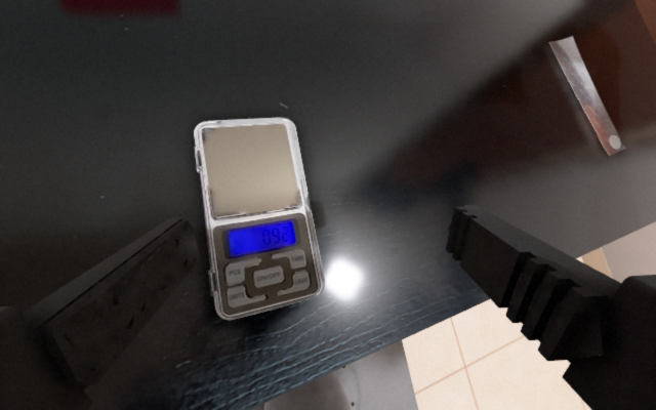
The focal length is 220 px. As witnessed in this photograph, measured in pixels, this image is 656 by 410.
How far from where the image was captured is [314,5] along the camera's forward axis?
0.181m

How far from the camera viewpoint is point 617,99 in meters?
0.268

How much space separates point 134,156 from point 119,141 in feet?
0.040

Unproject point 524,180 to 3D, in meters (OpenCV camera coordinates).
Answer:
(0.187, -0.023, 0.206)

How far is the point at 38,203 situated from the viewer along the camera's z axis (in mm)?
116

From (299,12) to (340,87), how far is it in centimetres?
7.1

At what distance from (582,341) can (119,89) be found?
0.722 ft

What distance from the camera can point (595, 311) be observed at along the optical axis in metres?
0.035

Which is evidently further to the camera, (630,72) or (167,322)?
(630,72)

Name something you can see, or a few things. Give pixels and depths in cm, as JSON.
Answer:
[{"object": "silver digital scale", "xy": [281, 260], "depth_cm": 12.5}, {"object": "silver strip", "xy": [602, 125], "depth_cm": 24.9}]

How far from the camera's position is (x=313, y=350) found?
0.448 feet

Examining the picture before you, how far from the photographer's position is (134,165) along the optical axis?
13.0cm

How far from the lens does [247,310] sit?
0.382 ft

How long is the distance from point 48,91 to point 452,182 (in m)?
0.279

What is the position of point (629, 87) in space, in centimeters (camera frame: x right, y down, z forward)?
(39.1, -15.2, 27.9)

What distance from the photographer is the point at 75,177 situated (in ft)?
0.399

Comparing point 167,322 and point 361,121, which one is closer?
point 167,322

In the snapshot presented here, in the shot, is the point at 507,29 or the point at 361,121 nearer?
the point at 361,121
